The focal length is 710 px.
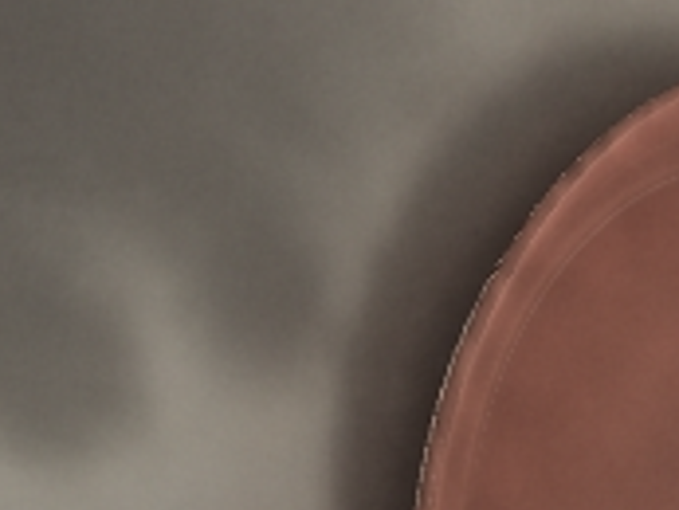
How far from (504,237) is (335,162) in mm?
39

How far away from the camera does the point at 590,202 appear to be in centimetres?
14.1

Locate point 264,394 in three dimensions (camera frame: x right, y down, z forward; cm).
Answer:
(-1.2, 2.5, 12.9)

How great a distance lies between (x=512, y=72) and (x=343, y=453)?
85mm

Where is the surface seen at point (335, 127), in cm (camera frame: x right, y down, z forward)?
(0.1, -2.4, 13.5)

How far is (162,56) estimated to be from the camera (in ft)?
0.413

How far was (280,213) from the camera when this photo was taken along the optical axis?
131 mm

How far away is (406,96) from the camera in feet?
0.459

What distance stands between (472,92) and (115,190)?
7.2 centimetres

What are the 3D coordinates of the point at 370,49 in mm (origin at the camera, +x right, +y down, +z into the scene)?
(7, -39, 138)

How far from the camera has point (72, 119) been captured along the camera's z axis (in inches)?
4.77

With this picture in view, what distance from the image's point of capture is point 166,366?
0.124 metres

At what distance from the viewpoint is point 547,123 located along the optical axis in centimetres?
15.0

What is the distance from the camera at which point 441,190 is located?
142 mm

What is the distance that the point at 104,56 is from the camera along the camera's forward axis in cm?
12.3
